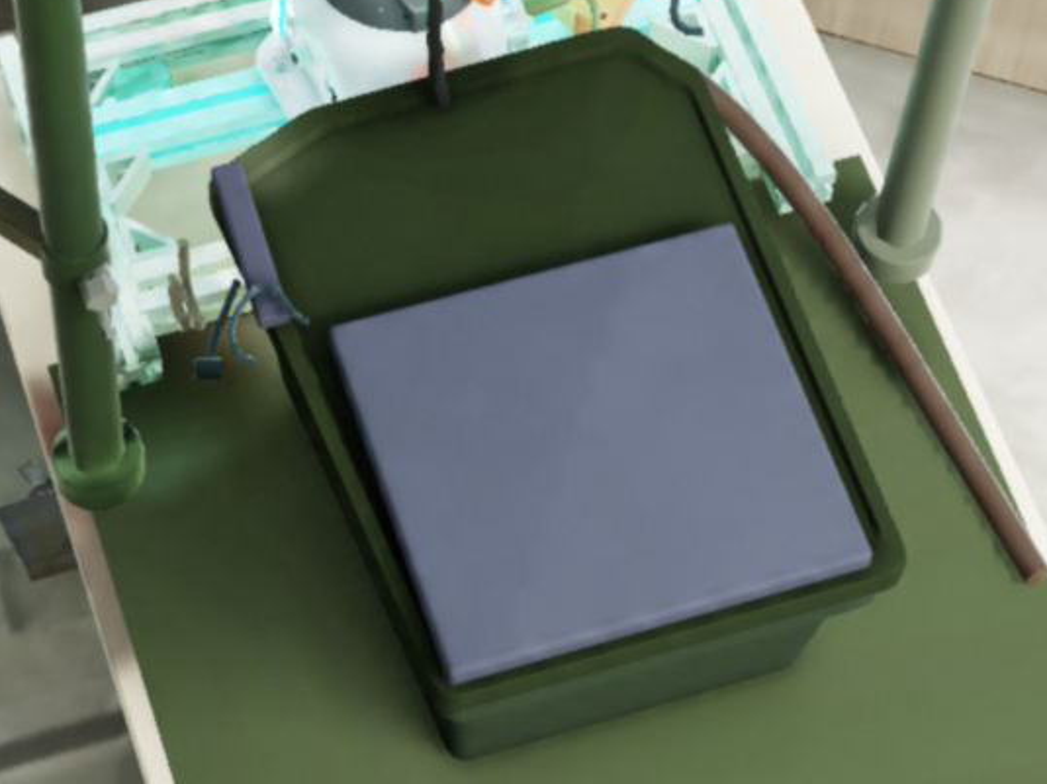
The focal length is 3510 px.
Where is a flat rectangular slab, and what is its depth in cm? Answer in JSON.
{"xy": [648, 435], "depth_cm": 207.4}
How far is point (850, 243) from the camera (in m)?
2.359
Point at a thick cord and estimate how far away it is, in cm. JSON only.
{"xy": [834, 249], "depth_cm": 235.1}
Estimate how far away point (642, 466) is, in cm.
206.3
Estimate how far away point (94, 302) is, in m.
2.038
